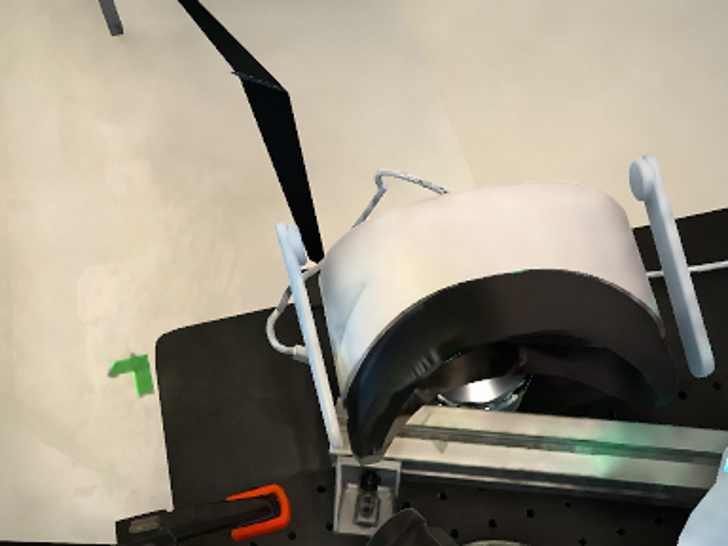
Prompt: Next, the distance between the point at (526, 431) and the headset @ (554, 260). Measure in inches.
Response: around 4.6 inches

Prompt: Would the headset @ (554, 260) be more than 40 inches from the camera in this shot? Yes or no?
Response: no

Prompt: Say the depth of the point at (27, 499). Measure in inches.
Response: around 53.7 inches

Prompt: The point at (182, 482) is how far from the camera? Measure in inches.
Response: around 24.6 inches

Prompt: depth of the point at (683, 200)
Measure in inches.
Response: around 63.3 inches

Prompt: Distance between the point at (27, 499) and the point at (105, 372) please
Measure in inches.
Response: around 8.8 inches

